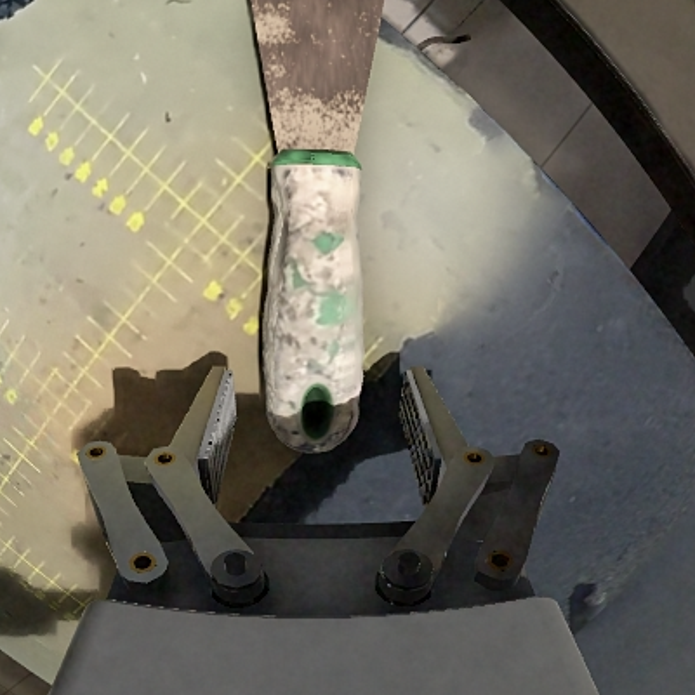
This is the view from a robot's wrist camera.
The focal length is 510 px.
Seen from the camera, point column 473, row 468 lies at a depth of 0.131 m.
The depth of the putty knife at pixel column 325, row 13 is 0.167 m.
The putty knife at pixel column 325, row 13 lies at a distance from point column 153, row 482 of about 0.175 m.
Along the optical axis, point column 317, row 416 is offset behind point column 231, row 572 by 0.105 m.
